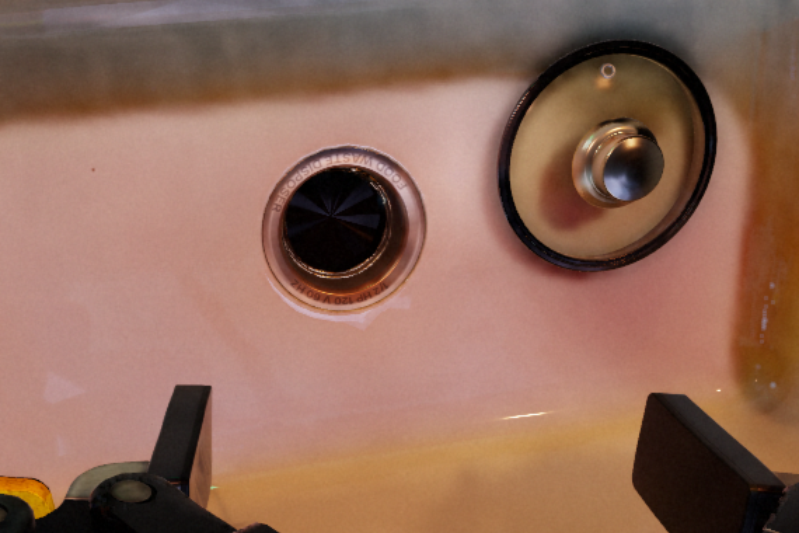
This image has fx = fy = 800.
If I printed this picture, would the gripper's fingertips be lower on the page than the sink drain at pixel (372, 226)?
Yes.
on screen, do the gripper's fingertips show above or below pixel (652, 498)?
Above.
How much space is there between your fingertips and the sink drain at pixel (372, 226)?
44.2 centimeters.
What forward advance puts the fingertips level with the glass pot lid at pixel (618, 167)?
34.5 centimeters.
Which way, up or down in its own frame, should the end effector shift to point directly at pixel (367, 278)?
Down.
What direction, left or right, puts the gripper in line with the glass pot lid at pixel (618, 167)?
Right.
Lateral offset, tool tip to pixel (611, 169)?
Right: 18.2 centimeters.
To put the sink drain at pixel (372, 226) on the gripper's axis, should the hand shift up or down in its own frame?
Down.
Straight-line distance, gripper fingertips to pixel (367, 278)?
41.1 centimeters.
